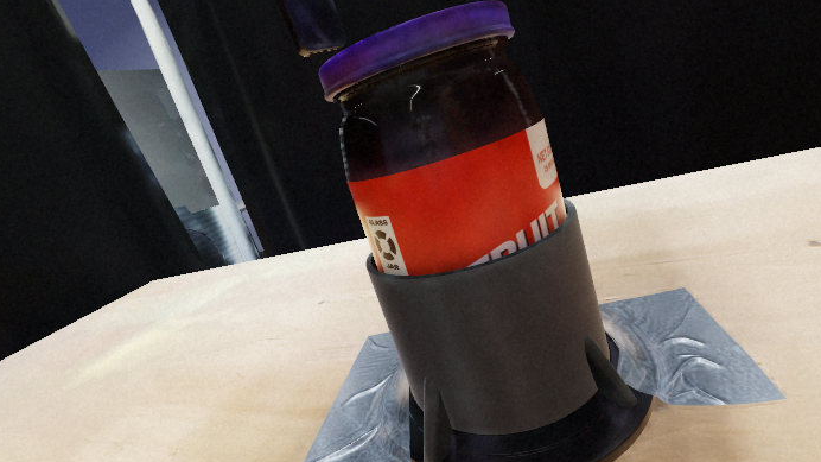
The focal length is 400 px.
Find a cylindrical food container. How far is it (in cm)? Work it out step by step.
Location: (438, 131)
Edge pixels: (415, 59), (482, 262)
Size in pixels = sqrt((482 - 415)^2 + (262 - 59)^2) = 214 px
True size ≈ 6.0 cm
Distance from the camera = focal length * true size / size in pixels = 400 * 6.0 / 214 = 11.2 cm
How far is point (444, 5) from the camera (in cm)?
53.7
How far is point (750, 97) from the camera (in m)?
0.494
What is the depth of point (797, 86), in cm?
46.9
